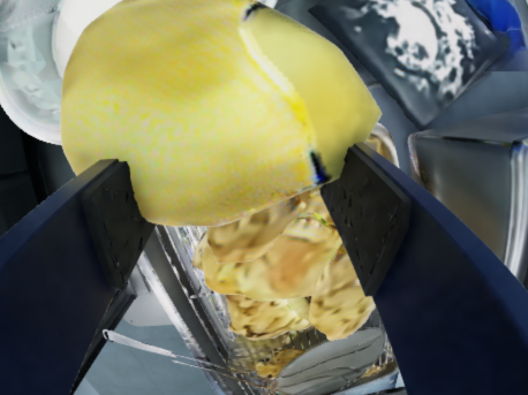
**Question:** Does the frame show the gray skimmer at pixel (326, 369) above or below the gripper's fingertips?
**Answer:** below

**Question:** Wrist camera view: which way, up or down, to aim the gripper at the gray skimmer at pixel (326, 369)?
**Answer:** down

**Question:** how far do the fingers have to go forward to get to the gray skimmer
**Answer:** ~5.8 cm

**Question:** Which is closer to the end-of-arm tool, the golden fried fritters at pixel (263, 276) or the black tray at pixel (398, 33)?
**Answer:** the golden fried fritters

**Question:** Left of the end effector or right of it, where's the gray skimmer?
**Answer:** right

